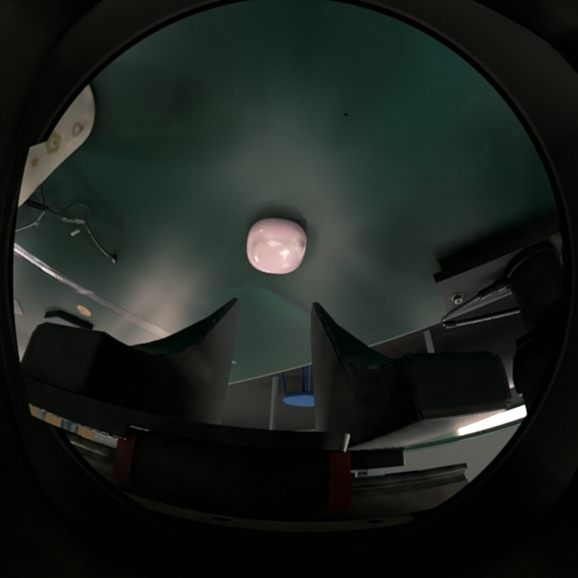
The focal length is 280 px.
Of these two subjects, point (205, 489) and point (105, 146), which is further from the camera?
point (105, 146)

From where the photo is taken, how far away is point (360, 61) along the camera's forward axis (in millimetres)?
119

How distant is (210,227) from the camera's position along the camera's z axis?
23.0 cm

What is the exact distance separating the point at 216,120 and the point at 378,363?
6.59 inches

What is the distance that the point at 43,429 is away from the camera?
0.39 inches

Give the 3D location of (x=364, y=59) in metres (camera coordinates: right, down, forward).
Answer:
(0.043, -0.130, 0.118)

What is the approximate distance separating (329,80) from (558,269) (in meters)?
0.237

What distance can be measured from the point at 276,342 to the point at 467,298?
263mm

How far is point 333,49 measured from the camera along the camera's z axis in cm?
11.5

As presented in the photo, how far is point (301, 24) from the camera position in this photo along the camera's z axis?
0.340ft

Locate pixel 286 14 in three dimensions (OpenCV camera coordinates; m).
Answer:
(-0.001, -0.146, 0.099)

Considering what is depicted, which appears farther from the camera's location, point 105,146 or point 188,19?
point 105,146

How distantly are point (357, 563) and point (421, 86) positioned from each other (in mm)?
195

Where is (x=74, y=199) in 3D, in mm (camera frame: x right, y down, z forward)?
(-198, -82, 198)

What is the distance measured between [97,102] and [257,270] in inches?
8.13

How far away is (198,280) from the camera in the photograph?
29.1 cm

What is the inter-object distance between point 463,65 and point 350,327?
315mm

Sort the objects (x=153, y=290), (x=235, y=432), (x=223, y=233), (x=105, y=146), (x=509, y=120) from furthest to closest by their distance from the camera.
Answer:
(x=153, y=290) → (x=223, y=233) → (x=105, y=146) → (x=509, y=120) → (x=235, y=432)

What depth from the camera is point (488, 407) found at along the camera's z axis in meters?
0.032

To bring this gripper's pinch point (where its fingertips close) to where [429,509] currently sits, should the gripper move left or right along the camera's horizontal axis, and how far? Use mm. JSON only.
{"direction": "right", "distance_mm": 28}

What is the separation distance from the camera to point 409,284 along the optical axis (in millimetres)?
282

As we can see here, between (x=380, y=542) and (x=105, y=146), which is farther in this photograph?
(x=105, y=146)

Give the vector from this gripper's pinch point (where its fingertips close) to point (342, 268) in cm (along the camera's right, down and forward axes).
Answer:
(5.9, -2.4, 11.9)

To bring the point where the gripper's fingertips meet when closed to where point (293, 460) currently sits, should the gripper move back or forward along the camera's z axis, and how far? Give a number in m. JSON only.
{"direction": "back", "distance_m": 0.117}

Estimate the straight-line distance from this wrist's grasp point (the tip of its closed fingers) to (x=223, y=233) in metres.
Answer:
0.114

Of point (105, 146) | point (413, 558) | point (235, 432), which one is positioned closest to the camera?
point (413, 558)

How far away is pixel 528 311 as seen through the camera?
182 millimetres
